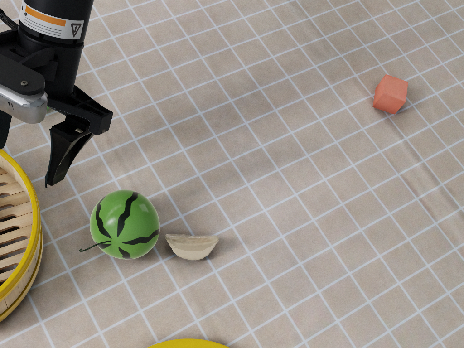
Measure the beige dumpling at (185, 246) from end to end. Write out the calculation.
True size ~ 4.8 cm
Endpoints: (170, 246), (213, 248)
Size in pixels = sqrt((213 - 170)**2 + (248 - 246)**2) = 43 px
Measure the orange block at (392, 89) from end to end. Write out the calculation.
True size ~ 4.8 cm
Endpoints: (385, 111), (396, 77)
Size in pixels = sqrt((396 - 385)**2 + (111 - 77)**2) = 36 px
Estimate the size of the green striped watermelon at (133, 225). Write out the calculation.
True size ~ 7.4 cm
Endpoints: (90, 218), (159, 230)
Size in pixels = sqrt((159 - 90)**2 + (230 - 218)**2) = 70 px
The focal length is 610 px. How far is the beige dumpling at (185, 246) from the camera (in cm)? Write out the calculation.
Distance from the camera = focal length * true size / size in pixels = 610 * 4.8 / 43 = 68.1 cm
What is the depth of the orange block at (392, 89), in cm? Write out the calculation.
Distance from the camera = focal length * true size / size in pixels = 610 * 4.8 / 36 = 81.3 cm
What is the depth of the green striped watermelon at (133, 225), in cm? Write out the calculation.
Distance from the camera = focal length * true size / size in pixels = 610 * 7.4 / 70 = 64.5 cm
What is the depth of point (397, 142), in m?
0.83
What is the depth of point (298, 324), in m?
0.68
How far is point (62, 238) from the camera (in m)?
0.68
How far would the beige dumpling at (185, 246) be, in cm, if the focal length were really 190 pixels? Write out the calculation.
Distance from the camera = focal length * true size / size in pixels = 190 * 4.8 / 43 = 21.2 cm
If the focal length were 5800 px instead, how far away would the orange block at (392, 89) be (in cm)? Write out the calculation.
Distance from the camera = focal length * true size / size in pixels = 5800 * 4.8 / 36 = 773.3 cm
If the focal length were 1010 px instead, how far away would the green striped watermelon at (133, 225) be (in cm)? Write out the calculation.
Distance from the camera = focal length * true size / size in pixels = 1010 * 7.4 / 70 = 106.8 cm
